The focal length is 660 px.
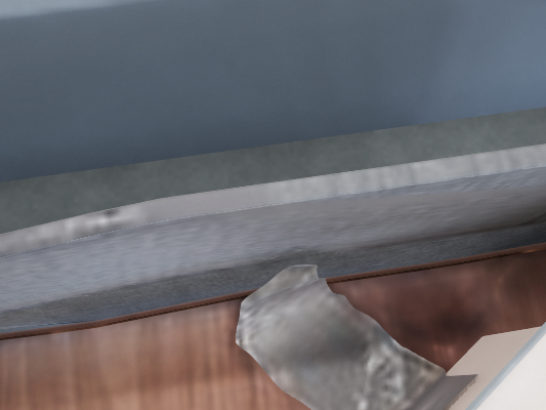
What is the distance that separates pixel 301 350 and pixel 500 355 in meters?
0.089

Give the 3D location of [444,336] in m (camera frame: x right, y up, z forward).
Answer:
(0.081, -0.062, 0.315)

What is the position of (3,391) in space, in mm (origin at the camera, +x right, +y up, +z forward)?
(-123, -85, 299)

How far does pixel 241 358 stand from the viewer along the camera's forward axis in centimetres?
30.8

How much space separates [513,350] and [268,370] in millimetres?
108

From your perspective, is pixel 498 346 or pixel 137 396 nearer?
pixel 498 346

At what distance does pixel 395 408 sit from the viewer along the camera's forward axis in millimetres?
302

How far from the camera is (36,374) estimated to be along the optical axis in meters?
0.301

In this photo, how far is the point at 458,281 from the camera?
0.322m

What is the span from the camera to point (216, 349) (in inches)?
12.13

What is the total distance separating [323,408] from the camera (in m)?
0.302

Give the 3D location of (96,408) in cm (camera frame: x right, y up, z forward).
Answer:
(-8.0, -9.2, 29.9)

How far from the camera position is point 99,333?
308 millimetres

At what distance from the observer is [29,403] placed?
0.298m

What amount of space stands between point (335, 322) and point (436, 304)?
0.164ft

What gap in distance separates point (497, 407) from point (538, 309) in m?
0.126

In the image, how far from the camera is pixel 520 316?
0.319 meters

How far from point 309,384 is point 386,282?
0.201 feet

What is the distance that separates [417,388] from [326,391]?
0.042 meters
